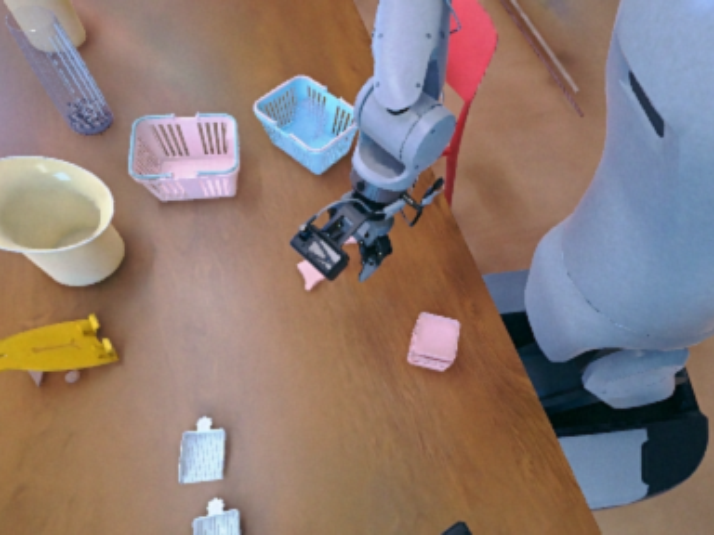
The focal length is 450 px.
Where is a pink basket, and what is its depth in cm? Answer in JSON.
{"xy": [205, 177], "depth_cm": 69.2}
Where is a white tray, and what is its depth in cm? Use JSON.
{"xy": [201, 454], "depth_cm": 57.9}
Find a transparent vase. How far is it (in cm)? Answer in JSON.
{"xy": [39, 39], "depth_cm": 64.4}
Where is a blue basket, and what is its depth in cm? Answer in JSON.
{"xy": [317, 151], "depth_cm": 74.2}
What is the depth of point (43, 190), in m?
0.619
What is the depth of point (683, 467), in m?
1.050
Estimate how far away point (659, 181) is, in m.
0.357
